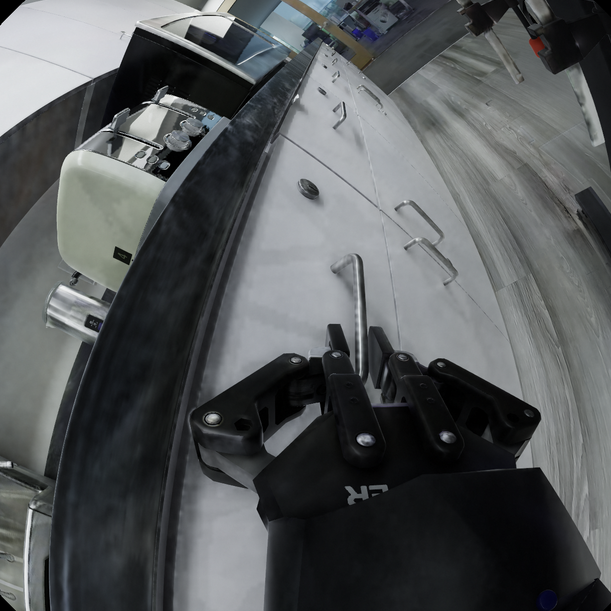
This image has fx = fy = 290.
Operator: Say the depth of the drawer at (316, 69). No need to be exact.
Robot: 24 in.
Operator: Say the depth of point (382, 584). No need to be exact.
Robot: 1 in.
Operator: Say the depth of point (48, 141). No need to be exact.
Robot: 18 in.
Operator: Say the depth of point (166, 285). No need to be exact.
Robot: 5 in.
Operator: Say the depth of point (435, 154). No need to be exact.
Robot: 52 in.
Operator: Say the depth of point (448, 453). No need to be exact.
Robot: 3 in.
